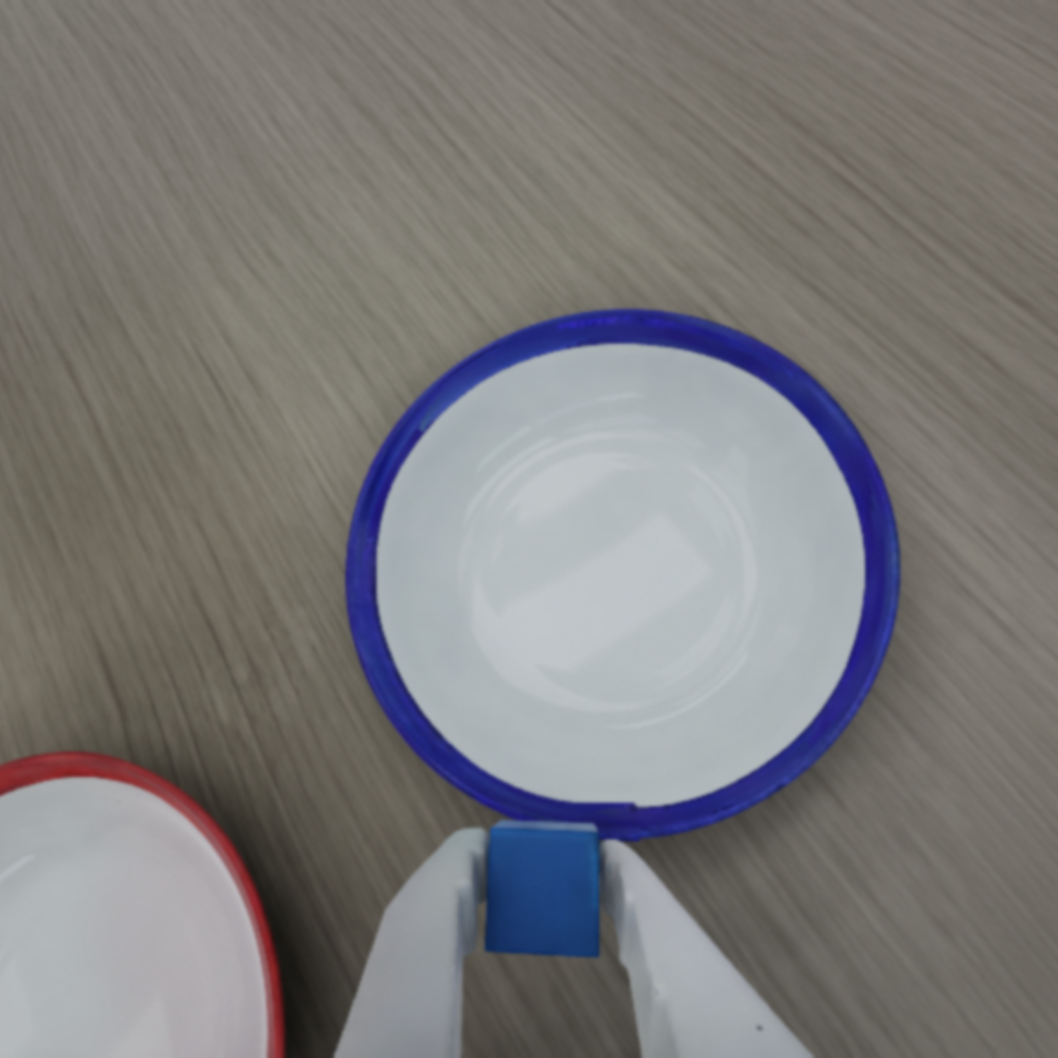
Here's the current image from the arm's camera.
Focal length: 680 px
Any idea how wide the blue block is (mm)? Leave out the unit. 19
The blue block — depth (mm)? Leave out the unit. 118
